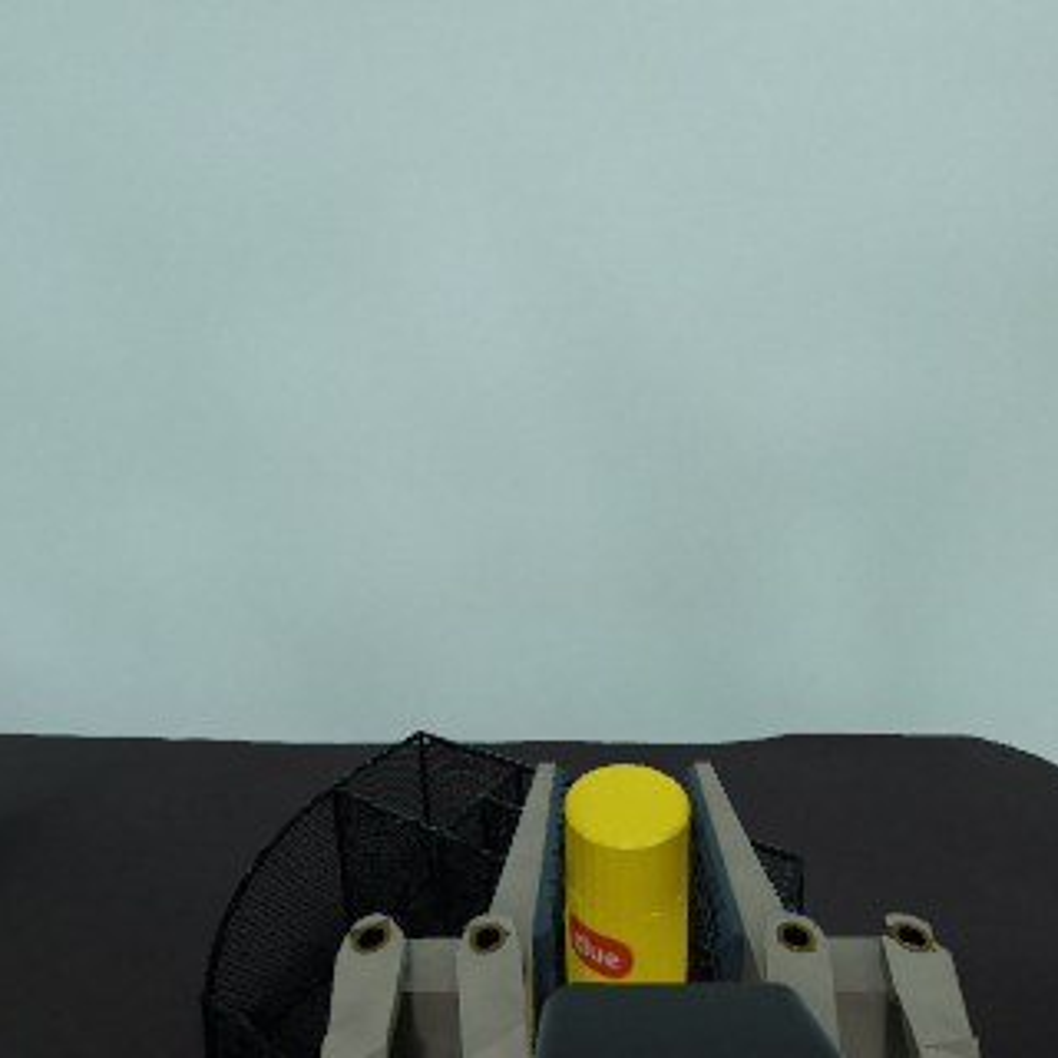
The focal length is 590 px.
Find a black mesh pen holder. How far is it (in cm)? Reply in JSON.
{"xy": [484, 801], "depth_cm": 28.9}
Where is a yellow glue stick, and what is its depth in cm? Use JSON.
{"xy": [606, 900], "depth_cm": 13.4}
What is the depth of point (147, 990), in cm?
30.2
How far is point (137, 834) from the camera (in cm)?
42.0
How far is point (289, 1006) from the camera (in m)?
0.288
